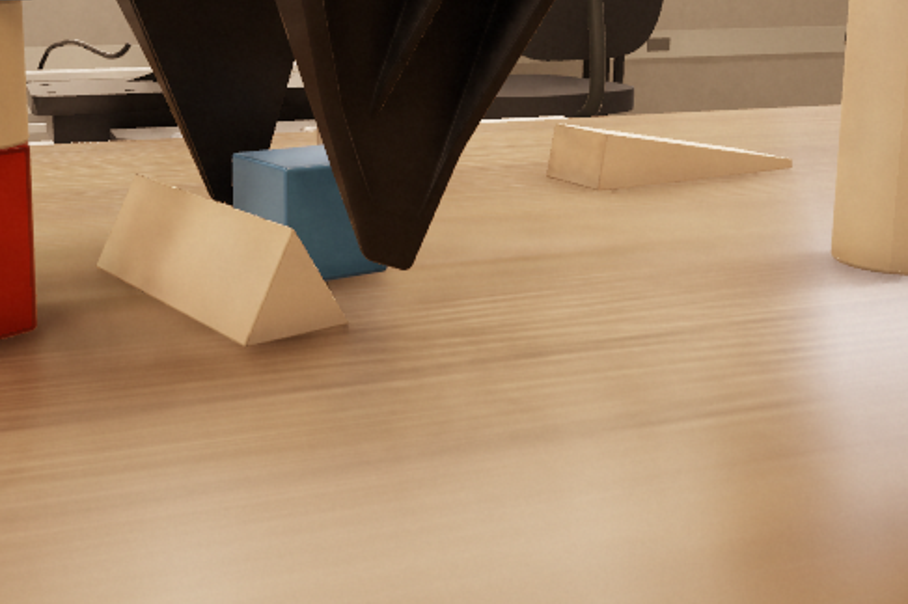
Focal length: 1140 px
### Looking at the plain wooden triangular prism, how wide is it? In m, please. Just the number.
0.026

### From this vantage point, how far off is the plain wooden triangular prism? In m, please. Just the number.
0.257

### Find the real distance, not the image one, between the tall plain wooden cylinder @ (907, 219) and the plain wooden triangular prism @ (196, 278). In m, please. Just the number.
0.174

